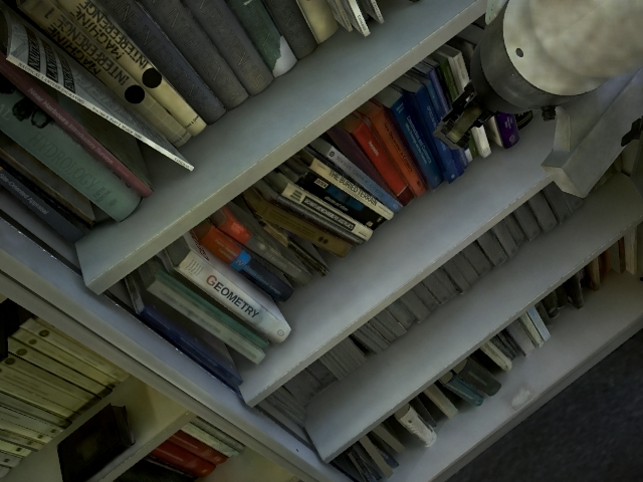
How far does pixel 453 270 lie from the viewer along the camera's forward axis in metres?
1.236

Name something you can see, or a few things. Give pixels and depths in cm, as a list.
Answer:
- green book (30,126): 61.6 cm
- thin white book (41,58): 60.6 cm
- ochre book (269,209): 91.4 cm
- cream book (40,9): 61.6 cm
- pale green manual (185,306): 85.0 cm

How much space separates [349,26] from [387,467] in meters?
1.140

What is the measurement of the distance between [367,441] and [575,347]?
0.633m

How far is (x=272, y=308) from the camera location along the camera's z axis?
1.009 metres

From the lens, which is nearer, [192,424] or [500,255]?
[192,424]

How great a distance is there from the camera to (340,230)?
1.017 meters

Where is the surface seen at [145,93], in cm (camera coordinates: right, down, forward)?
(-22.6, -18.9, 72.1)

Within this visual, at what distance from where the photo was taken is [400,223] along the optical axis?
1067 mm

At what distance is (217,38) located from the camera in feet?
2.364

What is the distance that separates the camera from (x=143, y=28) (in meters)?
0.678

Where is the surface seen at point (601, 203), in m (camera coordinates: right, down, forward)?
(0.645, -0.087, 1.298)

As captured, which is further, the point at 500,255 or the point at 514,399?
the point at 514,399

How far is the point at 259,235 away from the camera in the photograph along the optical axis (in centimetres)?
98.1

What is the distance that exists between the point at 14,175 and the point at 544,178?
2.703 feet

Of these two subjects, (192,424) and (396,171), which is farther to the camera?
(192,424)

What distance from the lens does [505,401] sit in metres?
1.512

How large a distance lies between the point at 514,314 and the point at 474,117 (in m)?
0.836
